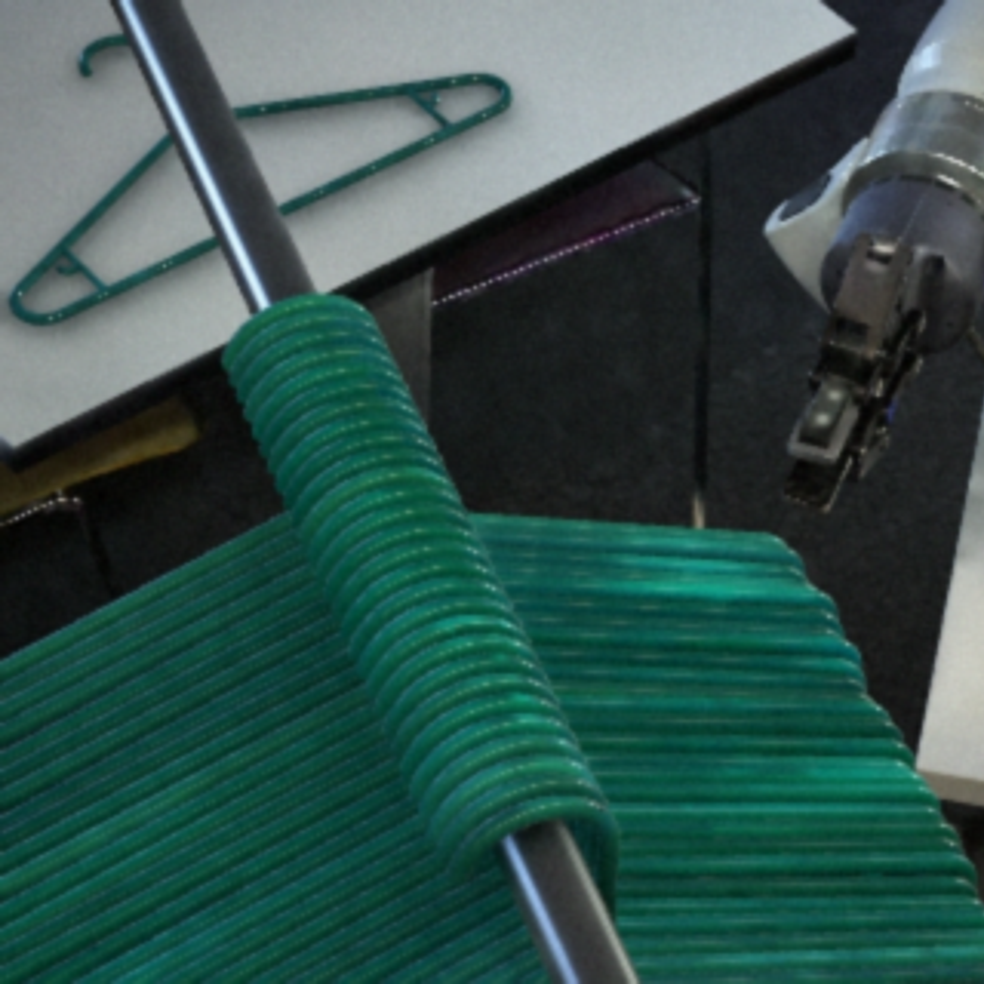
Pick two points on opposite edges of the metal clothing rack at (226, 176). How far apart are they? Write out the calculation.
Actual size ~ 2.6 cm
Opposite edges: (182, 160), (242, 132)
Size in the image = sqrt((242 - 182)**2 + (160 - 132)**2) = 66 px
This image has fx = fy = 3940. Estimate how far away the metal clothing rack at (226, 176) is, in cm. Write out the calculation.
Distance = focal length * actual size / size in the image = 3940 * 2.6 / 66 = 155.2 cm
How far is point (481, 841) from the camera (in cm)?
126.1
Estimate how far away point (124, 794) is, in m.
1.440
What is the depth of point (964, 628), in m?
2.516
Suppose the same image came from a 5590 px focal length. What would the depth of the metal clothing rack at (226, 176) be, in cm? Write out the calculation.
Distance = focal length * actual size / size in the image = 5590 * 2.6 / 66 = 220.2 cm
